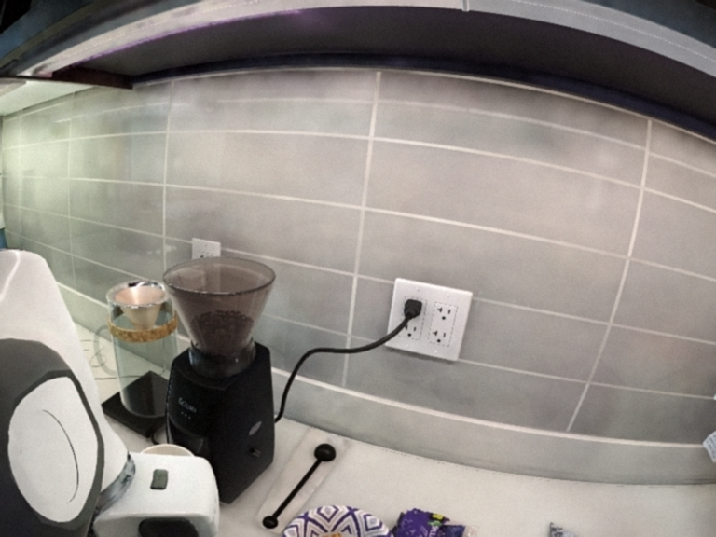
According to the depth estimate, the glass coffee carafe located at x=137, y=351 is 51.1 cm from the camera.
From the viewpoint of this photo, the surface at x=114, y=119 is 64.6 cm away.
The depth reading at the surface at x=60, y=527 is 6.4 cm.
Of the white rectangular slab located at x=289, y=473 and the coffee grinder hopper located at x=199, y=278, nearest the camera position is the coffee grinder hopper.
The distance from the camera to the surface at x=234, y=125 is 56.4 cm.
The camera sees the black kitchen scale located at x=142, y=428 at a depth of 52.0 cm.
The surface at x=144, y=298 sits 58.3 cm from the camera.
